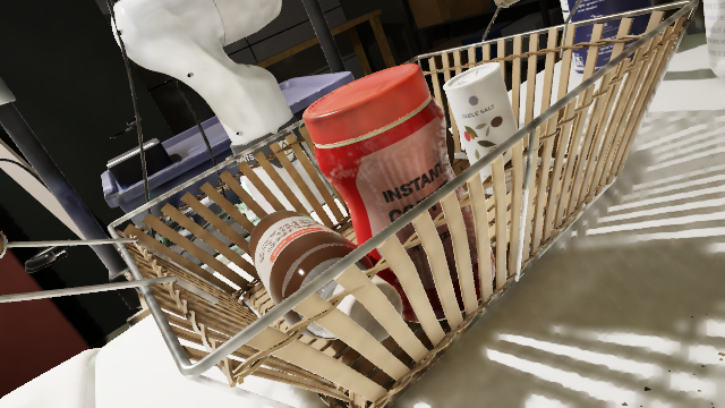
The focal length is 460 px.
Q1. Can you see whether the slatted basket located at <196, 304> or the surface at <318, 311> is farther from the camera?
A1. the slatted basket located at <196, 304>

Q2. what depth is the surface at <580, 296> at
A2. 23.3 cm

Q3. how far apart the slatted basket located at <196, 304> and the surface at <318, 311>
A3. 10.5 cm

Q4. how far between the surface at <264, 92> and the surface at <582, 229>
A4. 53.5 cm

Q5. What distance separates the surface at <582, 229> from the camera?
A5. 28.0 cm

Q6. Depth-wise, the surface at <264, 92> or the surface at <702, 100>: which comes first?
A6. the surface at <702, 100>

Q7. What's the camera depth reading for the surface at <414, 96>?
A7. 20.7 cm

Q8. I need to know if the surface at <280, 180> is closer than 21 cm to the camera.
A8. no

